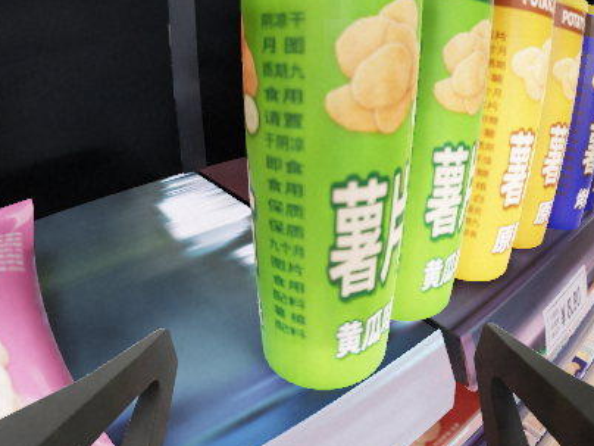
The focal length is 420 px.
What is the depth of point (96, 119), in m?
0.370
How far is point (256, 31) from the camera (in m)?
0.125
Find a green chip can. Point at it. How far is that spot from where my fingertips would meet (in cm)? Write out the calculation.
Where the fingertips would meet: at (324, 346), depth ≈ 11.4 cm
Green chip can: at (316, 9), depth ≈ 11.2 cm
Ahead = object depth − fingertip depth = 11.2 − 11.4 = -0.2 cm
Right of the fingertips ≈ -0.2 cm
Down from the fingertips ≈ -10.1 cm
Total distance = √(ahead² + right² + down²) = √((-0.2)² + (-0.2)² + (-10.1)²) = 10.1 cm
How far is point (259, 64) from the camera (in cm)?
13.0
